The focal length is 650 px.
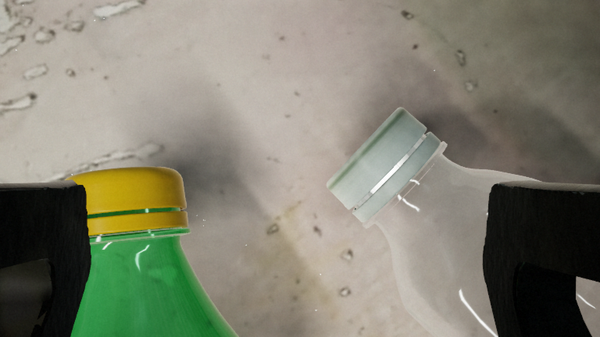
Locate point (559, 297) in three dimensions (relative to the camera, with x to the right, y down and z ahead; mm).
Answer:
(30, 15, 76)

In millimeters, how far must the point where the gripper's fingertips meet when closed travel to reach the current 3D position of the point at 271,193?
106

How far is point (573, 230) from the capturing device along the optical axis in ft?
0.20

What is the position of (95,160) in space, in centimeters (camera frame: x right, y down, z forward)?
(-6.0, -0.2, 19.2)

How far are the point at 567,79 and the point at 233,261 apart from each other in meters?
0.12

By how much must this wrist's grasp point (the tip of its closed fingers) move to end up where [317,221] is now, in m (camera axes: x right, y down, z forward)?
(0.007, 0.008, 0.105)

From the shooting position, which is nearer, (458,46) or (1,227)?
(1,227)

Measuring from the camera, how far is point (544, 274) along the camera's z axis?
0.07 m

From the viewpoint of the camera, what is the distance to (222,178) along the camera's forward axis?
192 millimetres

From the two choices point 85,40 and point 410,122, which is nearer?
point 410,122

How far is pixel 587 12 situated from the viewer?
0.665 feet

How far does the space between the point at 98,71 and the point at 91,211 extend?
66mm

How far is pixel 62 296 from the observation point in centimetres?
7.8

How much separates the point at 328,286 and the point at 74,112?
0.09 m

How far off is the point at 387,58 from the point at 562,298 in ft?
0.43

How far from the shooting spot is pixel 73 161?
19.1 cm

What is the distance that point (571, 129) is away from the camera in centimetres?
19.8

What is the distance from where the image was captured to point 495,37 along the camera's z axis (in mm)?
201

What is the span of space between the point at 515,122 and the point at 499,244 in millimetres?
125

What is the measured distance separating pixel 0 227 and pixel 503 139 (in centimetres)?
16.3

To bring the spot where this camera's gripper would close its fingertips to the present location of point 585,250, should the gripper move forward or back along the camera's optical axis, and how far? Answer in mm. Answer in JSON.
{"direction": "back", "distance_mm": 29}

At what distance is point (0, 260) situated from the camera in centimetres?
6.2

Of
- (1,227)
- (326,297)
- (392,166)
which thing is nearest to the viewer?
(1,227)

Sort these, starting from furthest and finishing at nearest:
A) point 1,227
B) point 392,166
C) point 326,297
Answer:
point 326,297 > point 392,166 > point 1,227

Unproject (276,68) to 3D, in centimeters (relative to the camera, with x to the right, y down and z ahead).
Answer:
(-0.7, -3.1, 19.7)

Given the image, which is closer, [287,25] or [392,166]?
[392,166]

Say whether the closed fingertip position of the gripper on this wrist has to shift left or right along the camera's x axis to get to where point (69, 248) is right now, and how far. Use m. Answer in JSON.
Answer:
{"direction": "left", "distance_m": 0.027}
